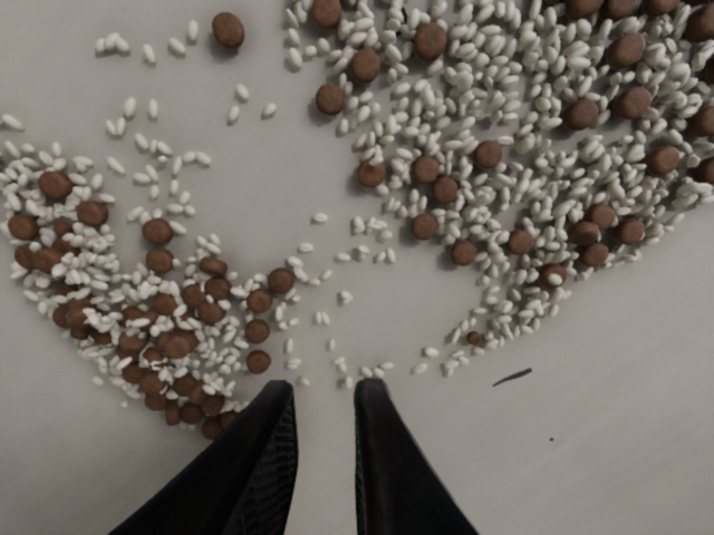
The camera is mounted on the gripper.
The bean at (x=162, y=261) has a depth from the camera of 0.094m.
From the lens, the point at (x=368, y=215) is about 0.094m away.
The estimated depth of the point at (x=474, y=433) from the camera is 0.115m.
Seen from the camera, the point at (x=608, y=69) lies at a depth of 0.082m.
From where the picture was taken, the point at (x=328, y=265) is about 0.099m away.
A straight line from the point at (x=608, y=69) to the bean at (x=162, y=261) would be 0.130m long.
